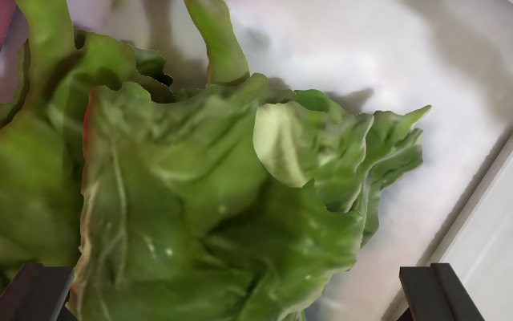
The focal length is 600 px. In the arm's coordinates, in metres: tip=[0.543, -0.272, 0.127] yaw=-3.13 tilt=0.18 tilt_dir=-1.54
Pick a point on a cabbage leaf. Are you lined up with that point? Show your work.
Cabbage leaf: at (291, 139)
Spot straight below the gripper: (242, 208)
Gap right in the image ≈ 0.015 m
Gap up in the image ≈ 0.025 m
Image right, in the arm's axes = (cos(yaw), sin(yaw)) = (cos(-3.13), sin(-3.13)) = (-1.000, -0.012)
Image up, in the arm's axes = (-sin(yaw), cos(yaw)) = (0.012, -1.000)
Move = gap right · image right + gap up · image up = 0.015 · (-1.000, -0.012) + 0.025 · (0.012, -1.000) = (-0.015, -0.025) m
New position = tip + move = (0.543, -0.272) + (-0.015, -0.025) = (0.528, -0.297) m
Length of the move = √((-0.015)² + (-0.025)²) = 0.029 m
Lined up (within 0.02 m)? 0.029 ≥ 0.02, so no
